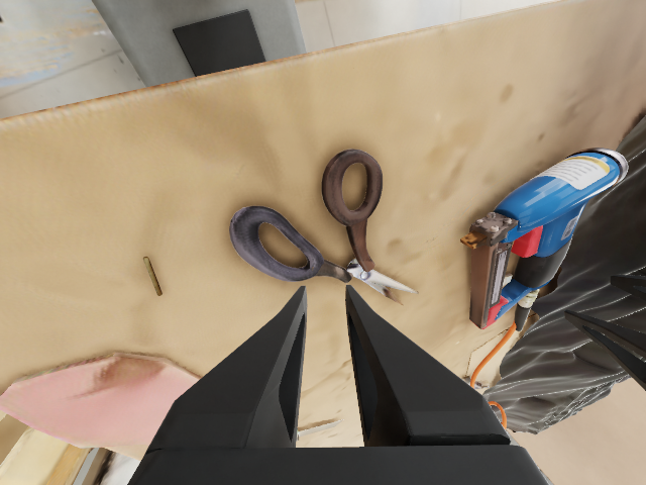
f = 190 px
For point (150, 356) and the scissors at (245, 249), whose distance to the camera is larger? point (150, 356)
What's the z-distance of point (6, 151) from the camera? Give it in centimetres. approximately 8.4 centimetres
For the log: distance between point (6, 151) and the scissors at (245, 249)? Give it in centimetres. approximately 10.6 centimetres
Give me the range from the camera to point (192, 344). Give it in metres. approximately 0.161 metres
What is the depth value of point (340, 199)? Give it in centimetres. approximately 13.2 centimetres
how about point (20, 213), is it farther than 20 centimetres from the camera nope
